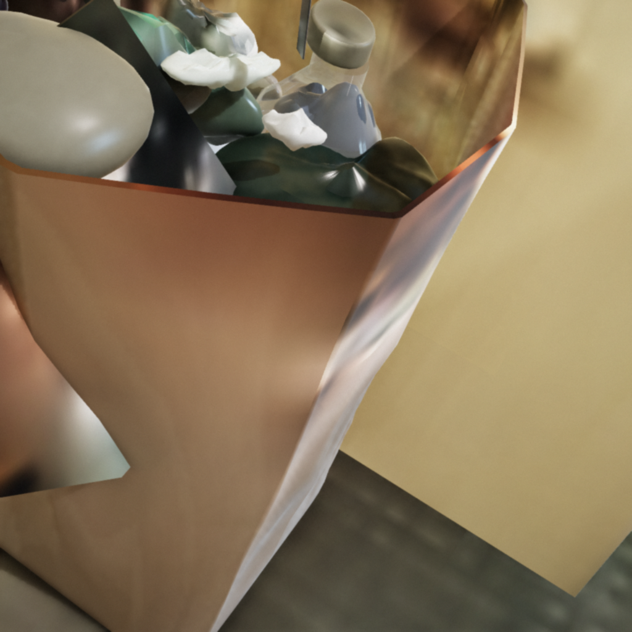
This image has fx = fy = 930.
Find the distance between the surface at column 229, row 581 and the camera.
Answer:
47.0 centimeters
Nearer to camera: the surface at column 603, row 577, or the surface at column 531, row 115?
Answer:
the surface at column 531, row 115
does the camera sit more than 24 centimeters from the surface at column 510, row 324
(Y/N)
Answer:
Y
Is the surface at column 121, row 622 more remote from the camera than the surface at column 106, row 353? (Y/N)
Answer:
Y
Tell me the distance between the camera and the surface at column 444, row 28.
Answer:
43.0 centimeters
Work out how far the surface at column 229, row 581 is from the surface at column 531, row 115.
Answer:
27.5 centimeters
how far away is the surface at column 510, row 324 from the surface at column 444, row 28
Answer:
17.9 centimeters
